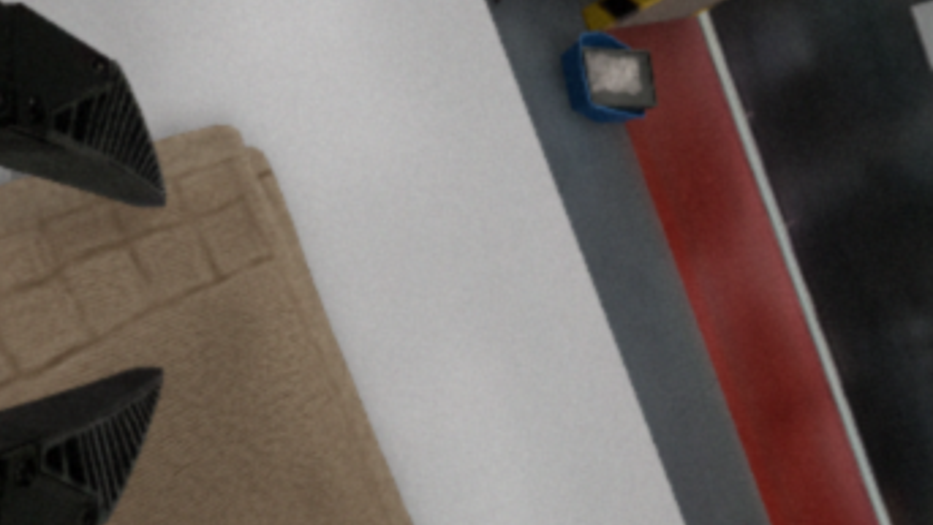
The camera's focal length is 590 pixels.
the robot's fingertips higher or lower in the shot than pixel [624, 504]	Higher.
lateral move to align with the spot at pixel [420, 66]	8 centimetres to the right.
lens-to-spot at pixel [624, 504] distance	41 centimetres.
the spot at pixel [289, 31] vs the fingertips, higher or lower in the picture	Higher.
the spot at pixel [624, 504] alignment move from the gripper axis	22 centimetres to the right, then 15 centimetres down.
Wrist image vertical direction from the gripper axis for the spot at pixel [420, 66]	Up.
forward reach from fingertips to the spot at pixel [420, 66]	19 centimetres.
